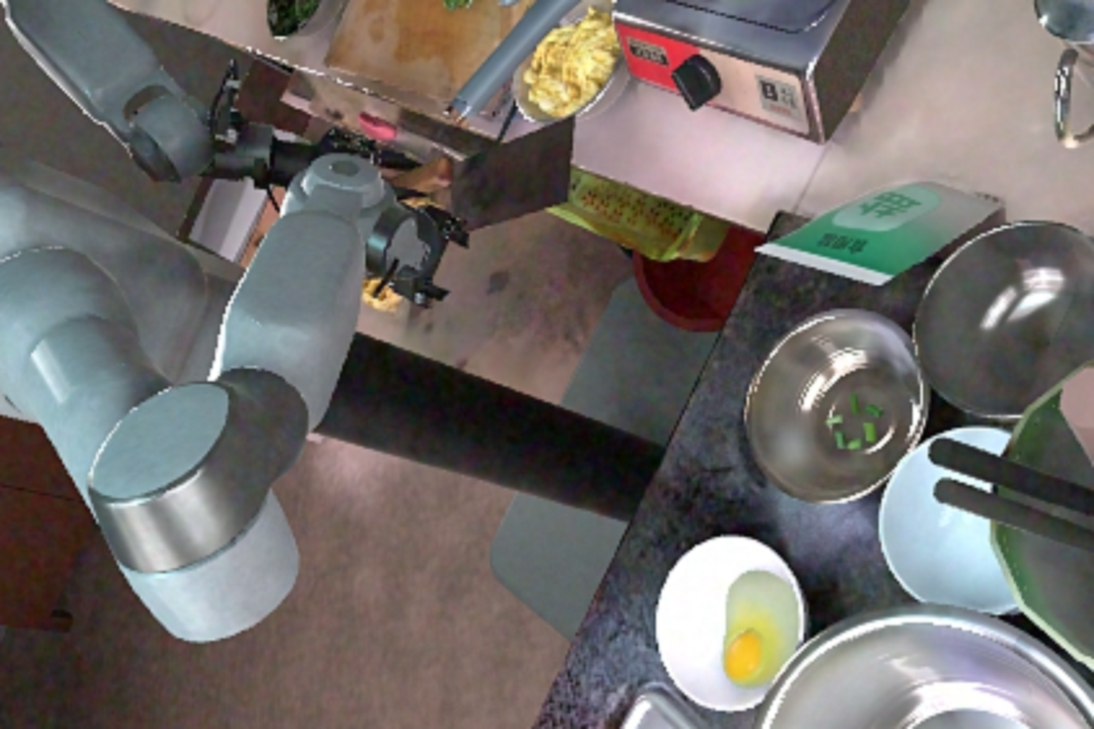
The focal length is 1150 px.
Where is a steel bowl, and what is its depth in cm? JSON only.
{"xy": [807, 463], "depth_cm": 100.6}
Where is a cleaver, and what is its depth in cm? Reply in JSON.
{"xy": [493, 195], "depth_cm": 126.1}
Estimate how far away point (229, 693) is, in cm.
291.3
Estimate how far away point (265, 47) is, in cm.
202.7
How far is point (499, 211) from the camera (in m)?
1.249
